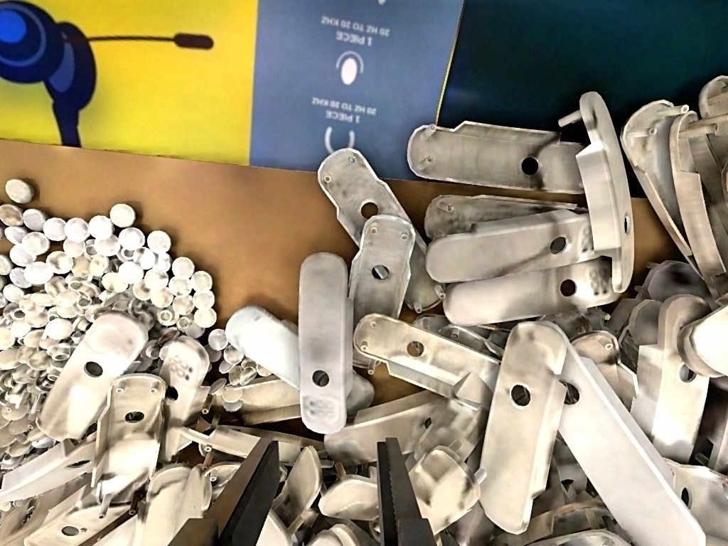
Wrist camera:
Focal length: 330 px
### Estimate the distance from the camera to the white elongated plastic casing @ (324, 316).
0.161m

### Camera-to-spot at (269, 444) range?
0.112m

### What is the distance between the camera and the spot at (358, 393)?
0.191m

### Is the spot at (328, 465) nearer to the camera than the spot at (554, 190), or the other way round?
the spot at (554, 190)

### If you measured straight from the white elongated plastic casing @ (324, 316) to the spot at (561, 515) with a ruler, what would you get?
0.139m

